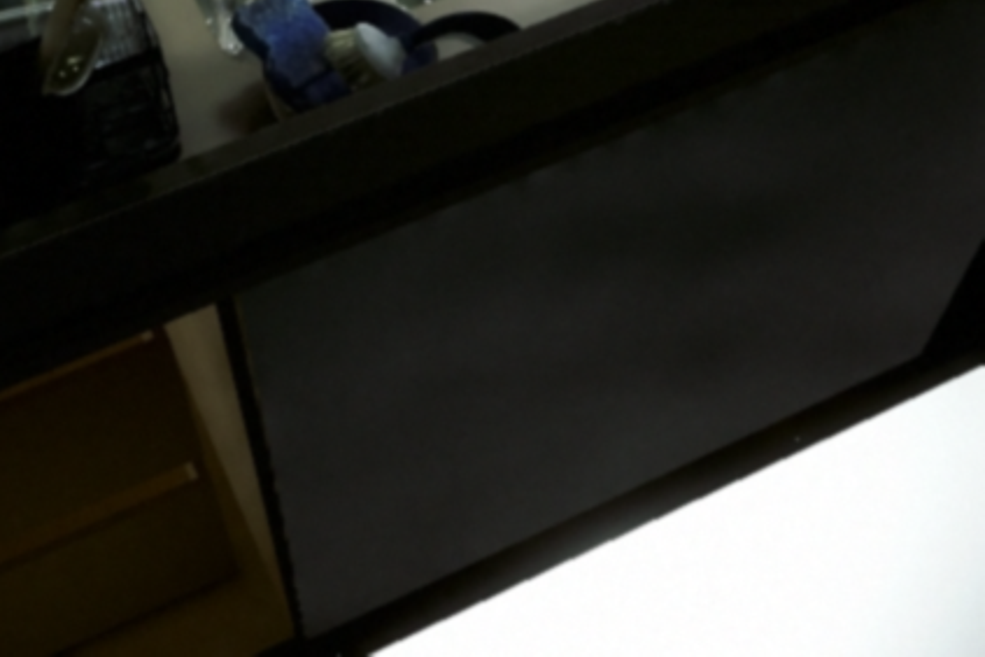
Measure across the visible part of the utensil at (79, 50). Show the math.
Physical size ≈ 6.2 cm
Endpoints: (57, 95), (99, 10)
Size in the image = √((99 - 57)² + (95 - 10)²) = 95 px
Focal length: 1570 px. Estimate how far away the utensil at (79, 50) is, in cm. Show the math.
Distance from the camera = focal length · physical size / size in the image = 1570 · 6.2 / 95 = 102.5 cm
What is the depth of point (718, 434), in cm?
186.8
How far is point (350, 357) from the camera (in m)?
1.30
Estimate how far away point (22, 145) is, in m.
1.09
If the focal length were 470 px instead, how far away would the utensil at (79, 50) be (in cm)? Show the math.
Distance from the camera = focal length · physical size / size in the image = 470 · 6.2 / 95 = 30.7 cm
